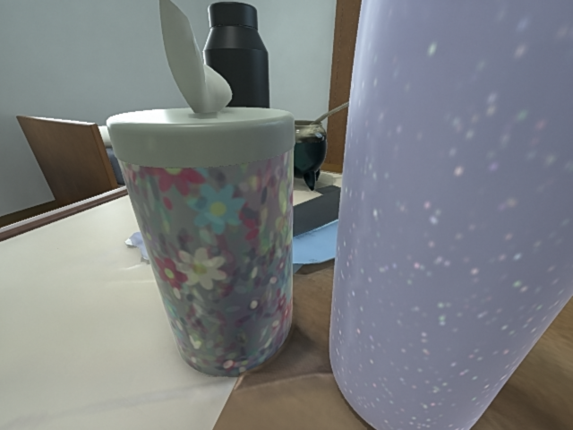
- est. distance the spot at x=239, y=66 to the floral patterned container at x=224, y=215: 39cm
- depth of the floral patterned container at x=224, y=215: 11cm
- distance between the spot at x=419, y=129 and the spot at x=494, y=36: 2cm
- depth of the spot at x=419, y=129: 7cm
